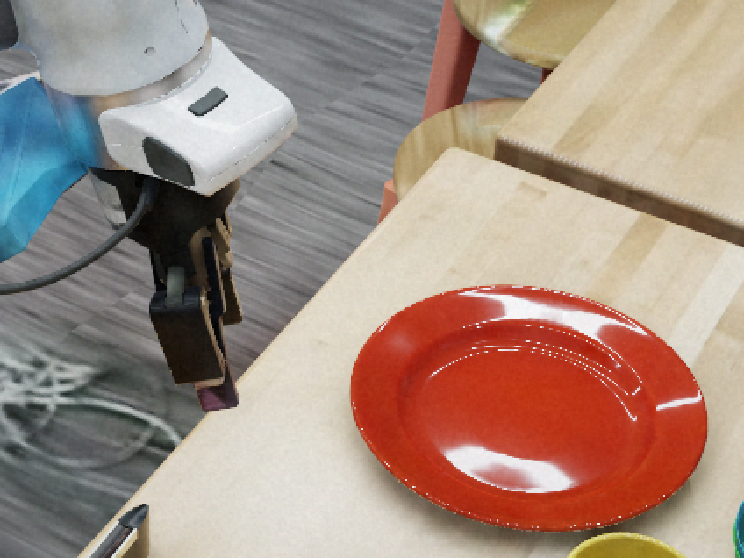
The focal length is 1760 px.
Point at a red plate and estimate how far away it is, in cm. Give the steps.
Position in the image: (541, 451)
Endpoints: (351, 383), (706, 433)
Size in the image = sqrt((706 - 351)^2 + (433 - 383)^2) = 359 px
Actual size: about 25.7 cm
Distance from the camera = focal length * actual size / size in the image = 1760 * 25.7 / 359 = 126.0 cm
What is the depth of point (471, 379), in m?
1.317
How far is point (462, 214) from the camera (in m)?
1.479
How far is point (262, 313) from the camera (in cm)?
281.1
